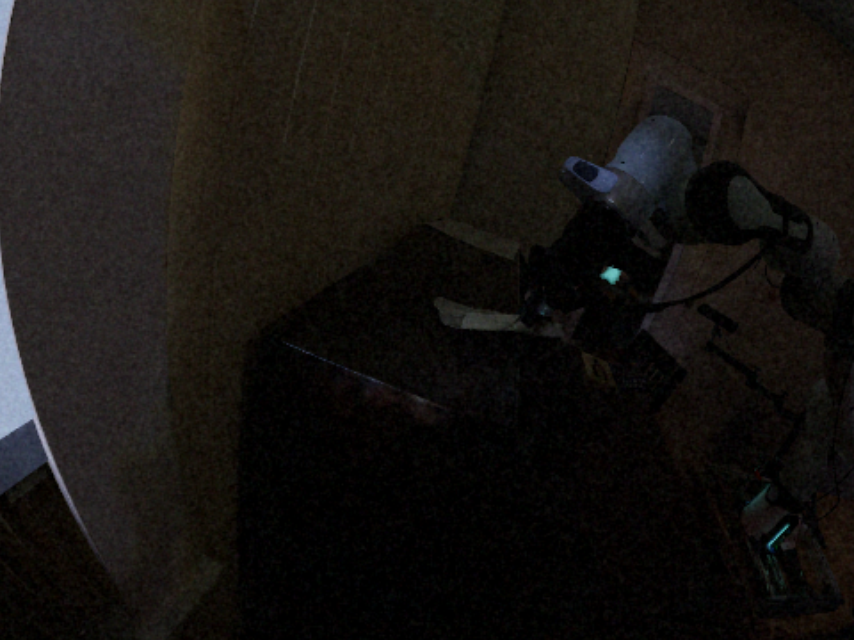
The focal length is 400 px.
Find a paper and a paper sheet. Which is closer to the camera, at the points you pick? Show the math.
Paper: at (509, 324), depth: about 47.9 cm
Paper sheet: at (509, 255), depth: about 100.0 cm
Depths: 47.9 < 100.0
Closer to the camera: paper
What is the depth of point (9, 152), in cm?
11.5
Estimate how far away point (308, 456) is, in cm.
42.9
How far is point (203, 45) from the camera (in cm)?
21.3
